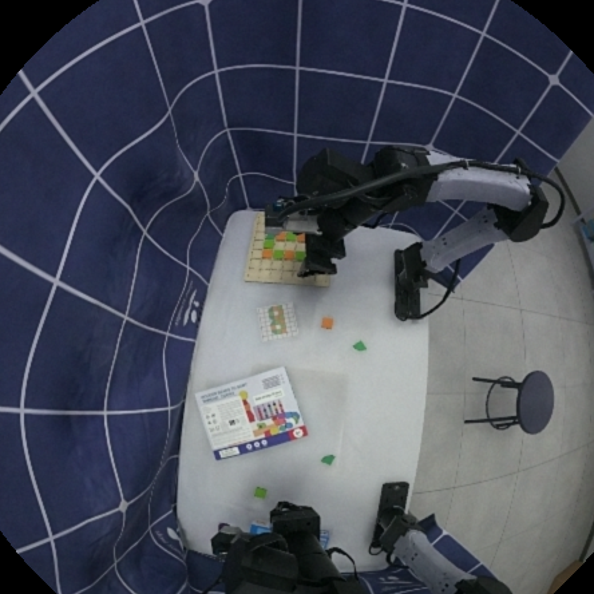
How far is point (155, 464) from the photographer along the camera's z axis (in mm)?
353

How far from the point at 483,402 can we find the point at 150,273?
1758 millimetres

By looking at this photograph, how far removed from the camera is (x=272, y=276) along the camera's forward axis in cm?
66.1

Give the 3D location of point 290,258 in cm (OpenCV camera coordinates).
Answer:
(-1.6, -10.0, 67.3)

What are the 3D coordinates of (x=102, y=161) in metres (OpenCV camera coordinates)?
(-0.254, -0.182, 0.238)

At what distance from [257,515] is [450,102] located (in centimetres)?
99.7

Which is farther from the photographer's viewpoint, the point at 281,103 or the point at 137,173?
the point at 281,103

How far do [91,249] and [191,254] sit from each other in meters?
0.313

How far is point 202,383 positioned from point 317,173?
522 millimetres

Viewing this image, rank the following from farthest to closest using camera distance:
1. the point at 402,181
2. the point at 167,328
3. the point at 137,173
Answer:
the point at 167,328 → the point at 137,173 → the point at 402,181

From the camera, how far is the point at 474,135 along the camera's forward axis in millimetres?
381

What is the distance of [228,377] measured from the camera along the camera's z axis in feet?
1.898

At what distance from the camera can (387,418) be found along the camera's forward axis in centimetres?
54.3

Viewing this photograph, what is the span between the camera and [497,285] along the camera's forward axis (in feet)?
4.834

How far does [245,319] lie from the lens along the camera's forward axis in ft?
2.061

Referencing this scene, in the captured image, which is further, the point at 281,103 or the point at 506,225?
the point at 281,103

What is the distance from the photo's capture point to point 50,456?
0.157 metres
